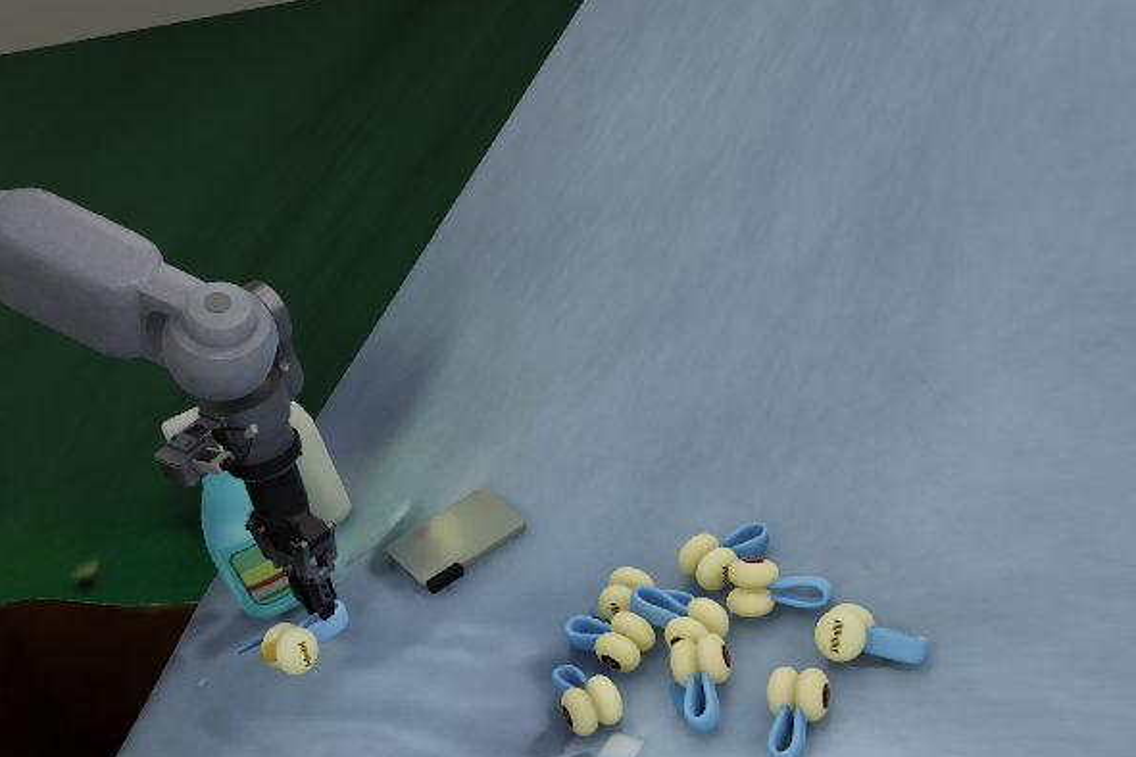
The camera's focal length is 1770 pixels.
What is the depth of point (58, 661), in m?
2.334
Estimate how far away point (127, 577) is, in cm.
321.9
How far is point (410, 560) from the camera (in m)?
1.779
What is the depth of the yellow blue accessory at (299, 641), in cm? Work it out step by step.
True size ≈ 8.9 cm
Opposite edges: (268, 664), (345, 608)
Size in the image = sqrt((345 - 268)^2 + (664 - 608)^2) = 95 px
Depth = focal length * true size / size in the image = 1770 * 8.9 / 95 = 165.8 cm
